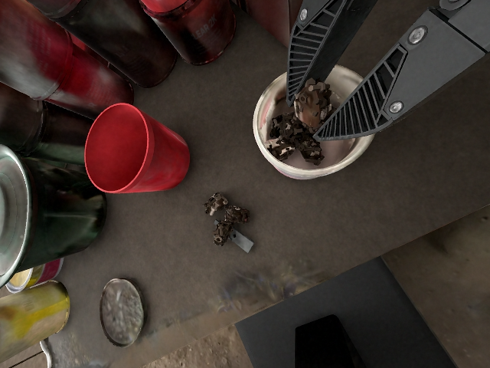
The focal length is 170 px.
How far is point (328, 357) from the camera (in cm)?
40.0
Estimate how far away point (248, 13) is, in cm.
24.8
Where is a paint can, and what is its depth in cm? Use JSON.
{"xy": [18, 332], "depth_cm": 27.0}
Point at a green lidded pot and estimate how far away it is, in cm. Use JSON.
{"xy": [52, 191], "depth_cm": 24.7}
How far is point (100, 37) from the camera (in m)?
0.214
